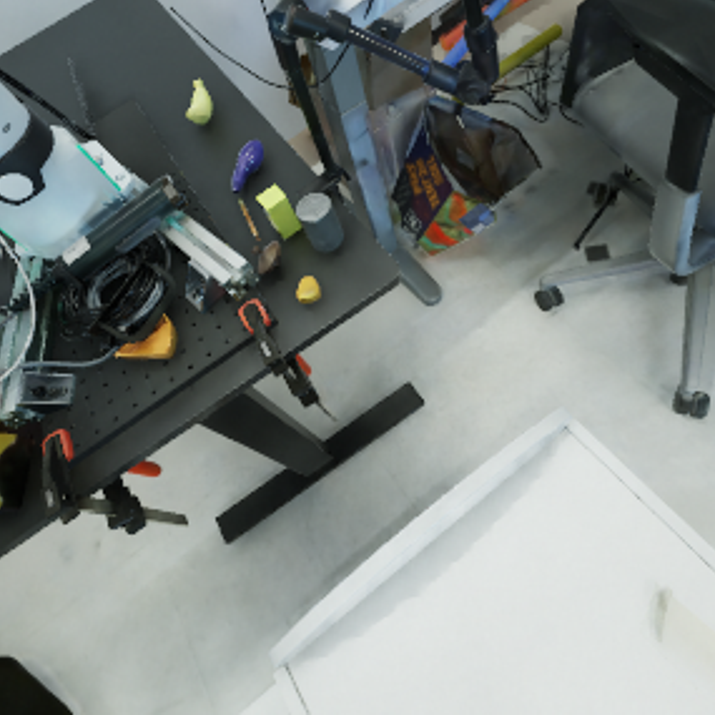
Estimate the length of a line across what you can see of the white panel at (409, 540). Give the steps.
Actual size ≈ 24.0 cm
Edges: (271, 657), (566, 409)
Size in pixels = sqrt((566 - 271)^2 + (657 - 409)^2) = 385 px
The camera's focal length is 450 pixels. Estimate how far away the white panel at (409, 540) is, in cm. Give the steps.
Depth = focal length * actual size / size in pixels = 450 * 24.0 / 385 = 28.1 cm
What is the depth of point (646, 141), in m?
0.783
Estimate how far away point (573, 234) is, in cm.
129.6
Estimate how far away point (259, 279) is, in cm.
55.7
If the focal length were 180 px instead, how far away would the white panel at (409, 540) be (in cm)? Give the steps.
Depth = focal length * actual size / size in pixels = 180 * 24.0 / 385 = 11.2 cm
